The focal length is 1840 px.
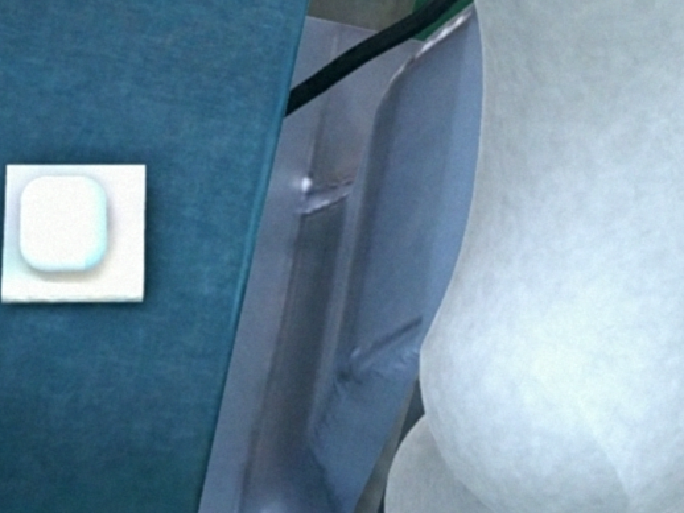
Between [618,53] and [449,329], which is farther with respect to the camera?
[449,329]

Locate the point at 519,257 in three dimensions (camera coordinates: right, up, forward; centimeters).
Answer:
(5.6, 0.0, 58.3)

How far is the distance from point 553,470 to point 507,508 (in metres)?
0.03

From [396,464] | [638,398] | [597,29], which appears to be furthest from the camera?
[396,464]

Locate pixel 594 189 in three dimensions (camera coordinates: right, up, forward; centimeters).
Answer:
(7.7, 2.1, 56.3)

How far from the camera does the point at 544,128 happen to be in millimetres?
567

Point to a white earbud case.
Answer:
(56,239)

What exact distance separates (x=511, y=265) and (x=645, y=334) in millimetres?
47

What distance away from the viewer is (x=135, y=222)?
100.4 cm

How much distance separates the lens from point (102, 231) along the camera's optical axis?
0.98 m

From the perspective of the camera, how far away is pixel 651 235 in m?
0.56

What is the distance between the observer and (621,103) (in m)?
0.55

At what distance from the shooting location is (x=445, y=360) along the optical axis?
0.60 meters

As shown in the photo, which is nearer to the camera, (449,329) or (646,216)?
(646,216)

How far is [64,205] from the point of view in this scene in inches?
38.65

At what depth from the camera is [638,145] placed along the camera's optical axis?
55.3 centimetres

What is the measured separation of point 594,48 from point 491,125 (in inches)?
2.45

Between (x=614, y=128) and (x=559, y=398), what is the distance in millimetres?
86
